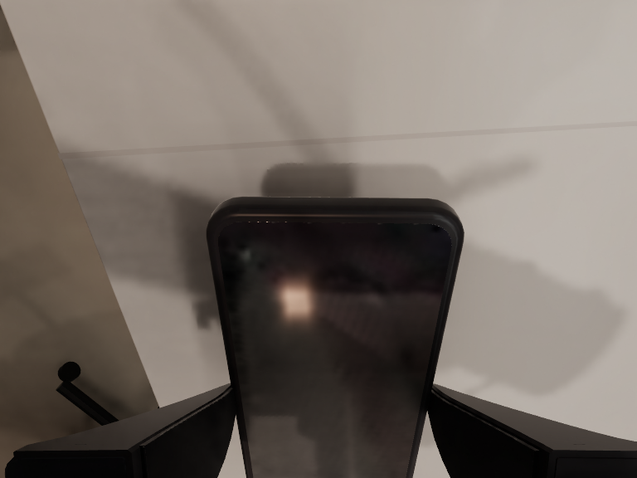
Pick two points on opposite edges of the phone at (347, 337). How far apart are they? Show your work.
True size: about 7.4 cm
Edges: (223, 337), (442, 337)
Size in pixels = 442 - 223 = 219 px
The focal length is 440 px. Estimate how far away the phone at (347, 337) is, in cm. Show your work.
Depth = focal length * true size / size in pixels = 440 * 7.4 / 219 = 14.9 cm
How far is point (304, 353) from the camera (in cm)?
15.2
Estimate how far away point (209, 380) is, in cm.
25.0
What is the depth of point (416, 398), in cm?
16.4
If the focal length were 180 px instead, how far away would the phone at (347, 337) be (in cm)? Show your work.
Depth = focal length * true size / size in pixels = 180 * 7.4 / 219 = 6.1 cm
